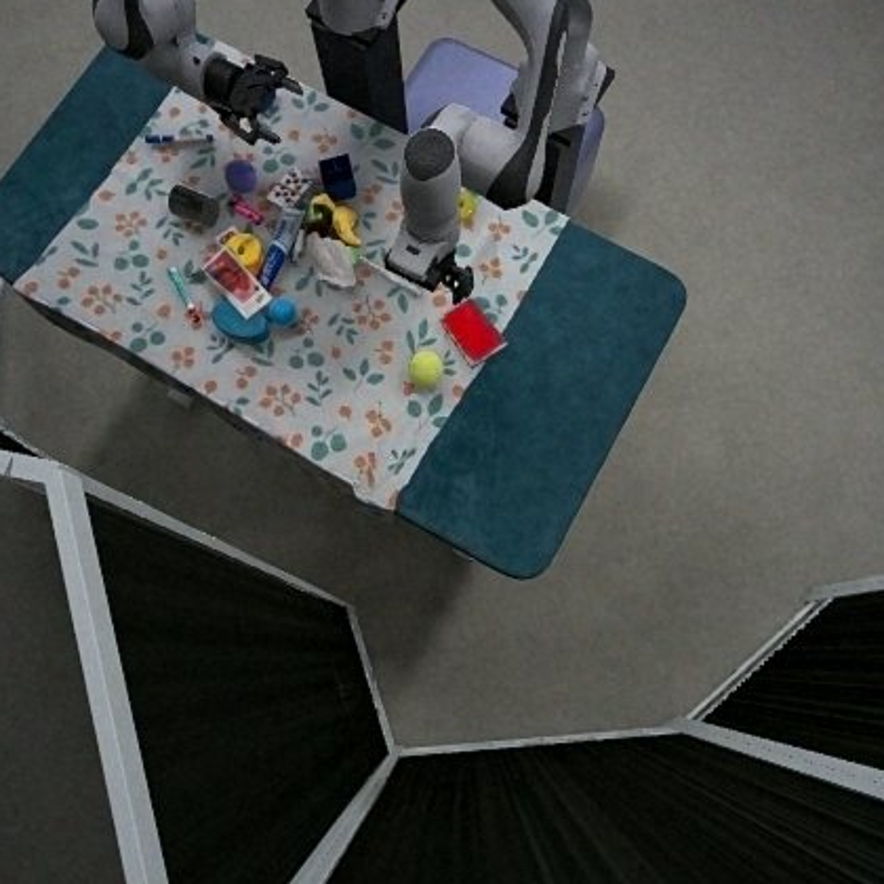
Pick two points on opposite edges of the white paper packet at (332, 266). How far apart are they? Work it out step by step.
Physical span ≈ 10.4 cm
Opposite edges: (325, 237), (338, 286)
Apparent span = sqrt((338 - 325)^2 + (286 - 237)^2) = 51 px
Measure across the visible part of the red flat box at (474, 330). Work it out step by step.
Physical span ≈ 8.5 cm
Opposite edges: (455, 344), (490, 320)
Apparent span = sqrt((490 - 455)^2 + (344 - 320)^2) = 42 px
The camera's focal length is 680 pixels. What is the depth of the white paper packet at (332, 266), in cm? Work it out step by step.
Distance from the camera = focal length * physical span / apparent span = 680 * 10.4 / 51 = 138.7 cm
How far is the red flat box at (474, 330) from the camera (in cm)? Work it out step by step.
Distance from the camera = focal length * physical span / apparent span = 680 * 8.5 / 42 = 137.6 cm
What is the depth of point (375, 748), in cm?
157.0
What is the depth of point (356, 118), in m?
1.47
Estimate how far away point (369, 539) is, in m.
2.02
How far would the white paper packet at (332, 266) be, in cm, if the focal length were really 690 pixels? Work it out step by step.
Distance from the camera = focal length * physical span / apparent span = 690 * 10.4 / 51 = 140.7 cm
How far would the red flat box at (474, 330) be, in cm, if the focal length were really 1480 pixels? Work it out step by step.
Distance from the camera = focal length * physical span / apparent span = 1480 * 8.5 / 42 = 299.5 cm
